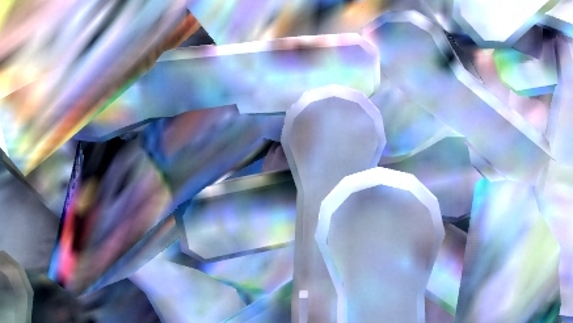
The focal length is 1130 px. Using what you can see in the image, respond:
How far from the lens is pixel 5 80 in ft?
0.40

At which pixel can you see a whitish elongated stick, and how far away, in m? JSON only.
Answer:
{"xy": [384, 259], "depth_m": 0.108}

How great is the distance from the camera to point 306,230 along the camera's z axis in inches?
5.33

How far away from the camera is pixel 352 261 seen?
108 millimetres

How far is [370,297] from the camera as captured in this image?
0.359 ft

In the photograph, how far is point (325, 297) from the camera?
13.8 cm

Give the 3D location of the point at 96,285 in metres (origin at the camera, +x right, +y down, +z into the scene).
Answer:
(-0.022, 0.014, 0.130)

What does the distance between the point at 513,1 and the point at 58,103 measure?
0.05m

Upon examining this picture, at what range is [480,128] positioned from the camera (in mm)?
137

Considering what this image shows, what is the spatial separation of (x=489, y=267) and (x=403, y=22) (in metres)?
0.03

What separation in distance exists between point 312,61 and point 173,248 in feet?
0.10

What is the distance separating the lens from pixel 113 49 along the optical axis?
0.13 metres

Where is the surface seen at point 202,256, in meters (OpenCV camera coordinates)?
(-0.010, 0.012, 0.137)

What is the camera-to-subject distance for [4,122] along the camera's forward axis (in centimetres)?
12.2

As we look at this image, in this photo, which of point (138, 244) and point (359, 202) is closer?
point (359, 202)

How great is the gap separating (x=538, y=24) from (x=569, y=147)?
15 mm

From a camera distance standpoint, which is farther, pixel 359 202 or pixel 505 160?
pixel 505 160
